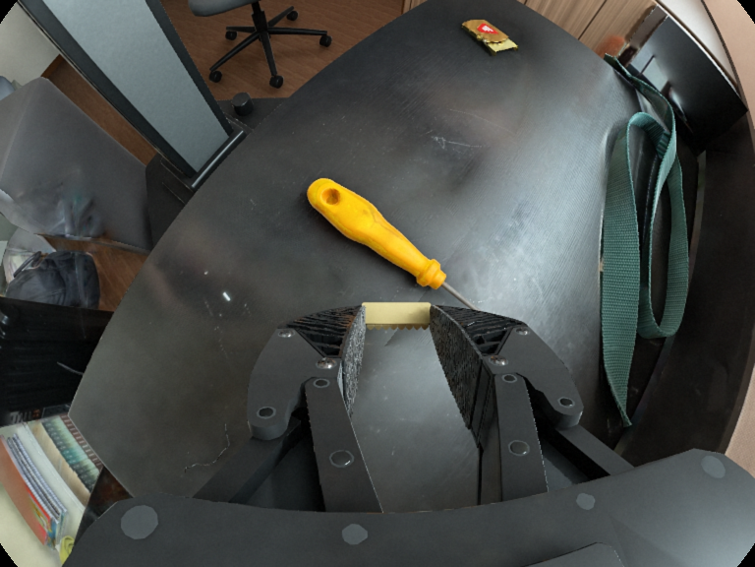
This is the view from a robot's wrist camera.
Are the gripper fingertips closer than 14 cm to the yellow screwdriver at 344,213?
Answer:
yep
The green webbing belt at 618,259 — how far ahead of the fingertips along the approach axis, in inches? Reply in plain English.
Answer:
Along where the gripper points, the separation between its tips and the green webbing belt at 618,259 is 2.1 in.
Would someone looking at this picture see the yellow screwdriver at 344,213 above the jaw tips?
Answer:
Yep.
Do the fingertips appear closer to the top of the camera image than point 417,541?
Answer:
Yep.
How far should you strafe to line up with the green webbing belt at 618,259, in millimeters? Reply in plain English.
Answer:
In the left-right direction, the green webbing belt at 618,259 is displaced from the claw by 182 mm to the right.
